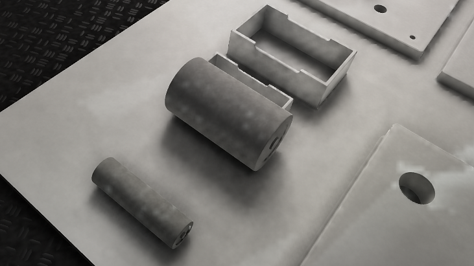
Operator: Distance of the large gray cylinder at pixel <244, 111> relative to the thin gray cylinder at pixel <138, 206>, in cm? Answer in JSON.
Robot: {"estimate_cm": 6.4}
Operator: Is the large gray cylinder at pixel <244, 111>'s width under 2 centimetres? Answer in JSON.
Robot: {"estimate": false}
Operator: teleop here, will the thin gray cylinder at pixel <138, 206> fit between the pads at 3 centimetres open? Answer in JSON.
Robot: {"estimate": true}
